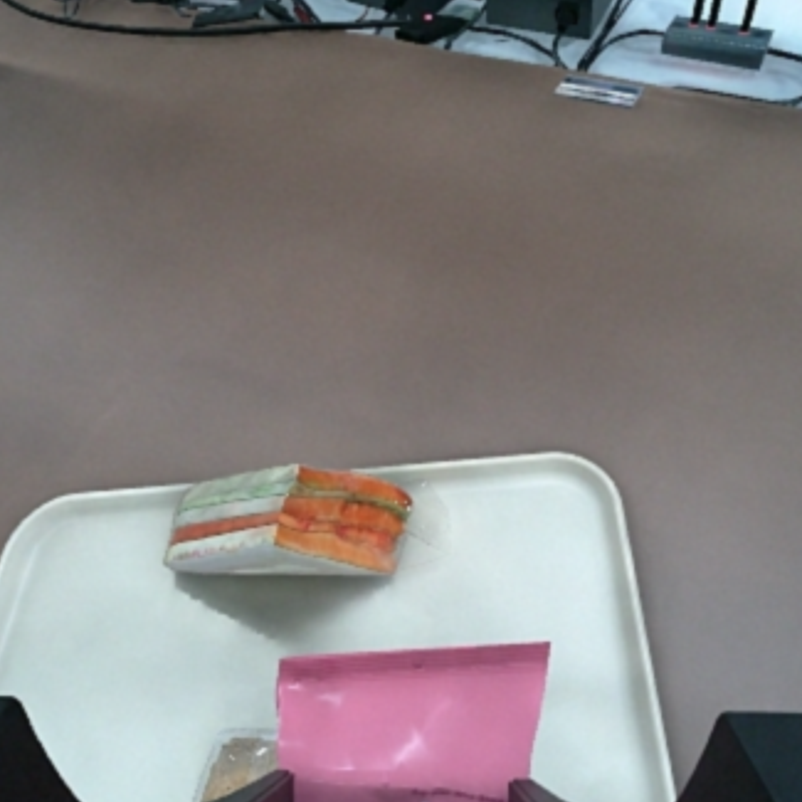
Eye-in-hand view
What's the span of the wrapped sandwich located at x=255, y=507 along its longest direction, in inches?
~6.3 in

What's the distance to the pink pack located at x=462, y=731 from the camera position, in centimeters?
~13.2 cm

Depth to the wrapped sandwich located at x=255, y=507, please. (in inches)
~12.4 in

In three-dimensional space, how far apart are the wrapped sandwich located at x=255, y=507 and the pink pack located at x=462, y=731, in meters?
~0.208 m

